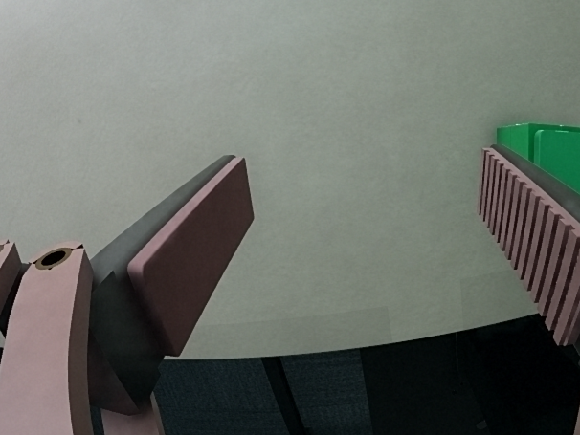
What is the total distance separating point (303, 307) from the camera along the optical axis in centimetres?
19.4

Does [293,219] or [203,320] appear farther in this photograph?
[203,320]

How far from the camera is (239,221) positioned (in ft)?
0.318

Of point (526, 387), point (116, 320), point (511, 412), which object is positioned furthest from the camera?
point (526, 387)

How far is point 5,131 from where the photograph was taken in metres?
0.219

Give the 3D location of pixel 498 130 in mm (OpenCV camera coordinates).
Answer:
(101, -43, 156)

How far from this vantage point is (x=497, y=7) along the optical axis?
145 millimetres

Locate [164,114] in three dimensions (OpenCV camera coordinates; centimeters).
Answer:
(-7.0, -5.6, 19.0)

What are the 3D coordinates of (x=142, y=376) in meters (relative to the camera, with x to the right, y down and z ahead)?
(-0.025, 0.025, 0.053)

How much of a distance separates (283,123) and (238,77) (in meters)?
0.034

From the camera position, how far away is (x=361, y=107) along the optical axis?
17.0 cm

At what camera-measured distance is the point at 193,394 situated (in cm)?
119.8

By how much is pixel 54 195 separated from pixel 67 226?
23 millimetres

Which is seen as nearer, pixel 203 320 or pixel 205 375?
pixel 203 320

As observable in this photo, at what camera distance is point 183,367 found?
1.180m

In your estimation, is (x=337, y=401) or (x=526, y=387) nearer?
(x=526, y=387)

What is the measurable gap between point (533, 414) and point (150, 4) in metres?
0.567

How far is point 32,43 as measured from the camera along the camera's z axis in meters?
0.202

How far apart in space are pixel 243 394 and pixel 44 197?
1117 mm

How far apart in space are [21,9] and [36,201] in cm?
14.9

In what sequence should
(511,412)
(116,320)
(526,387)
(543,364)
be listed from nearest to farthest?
(116,320)
(511,412)
(526,387)
(543,364)

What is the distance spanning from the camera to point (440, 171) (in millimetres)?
168
